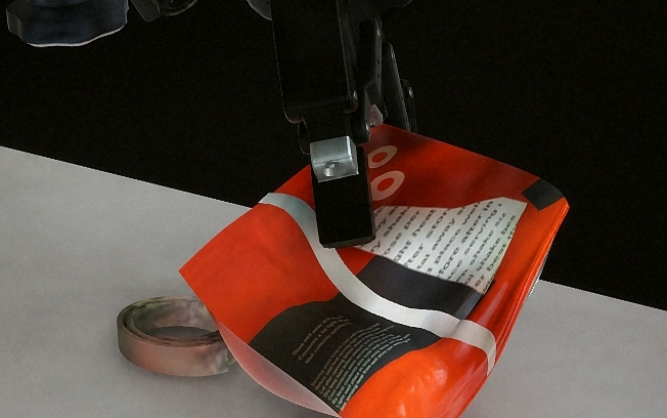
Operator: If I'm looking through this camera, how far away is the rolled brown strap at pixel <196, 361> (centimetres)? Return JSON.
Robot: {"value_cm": 149}
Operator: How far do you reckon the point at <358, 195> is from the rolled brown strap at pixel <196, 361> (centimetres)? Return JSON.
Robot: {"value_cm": 12}
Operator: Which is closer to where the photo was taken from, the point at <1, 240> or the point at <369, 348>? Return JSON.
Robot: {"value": "point at <369, 348>"}
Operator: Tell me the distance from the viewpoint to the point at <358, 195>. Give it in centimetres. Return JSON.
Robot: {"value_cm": 142}
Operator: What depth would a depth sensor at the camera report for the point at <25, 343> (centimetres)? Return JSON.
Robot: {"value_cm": 153}
